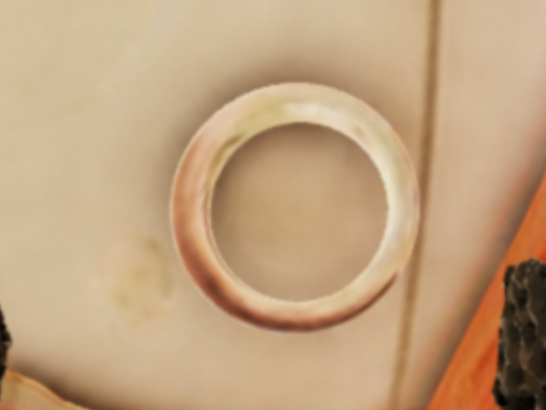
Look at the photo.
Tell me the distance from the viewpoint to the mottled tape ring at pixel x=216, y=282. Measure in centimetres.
Roughly 12.2 centimetres.
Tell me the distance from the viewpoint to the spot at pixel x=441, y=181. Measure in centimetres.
Roughly 15.3 centimetres.
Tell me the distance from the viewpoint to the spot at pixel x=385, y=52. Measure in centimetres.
Roughly 13.8 centimetres.
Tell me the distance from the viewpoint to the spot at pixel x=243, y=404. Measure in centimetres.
Roughly 17.0 centimetres.
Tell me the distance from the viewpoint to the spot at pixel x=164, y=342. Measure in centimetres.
Roughly 15.8 centimetres.
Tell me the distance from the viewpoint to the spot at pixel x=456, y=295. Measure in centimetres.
Roughly 16.7 centimetres.
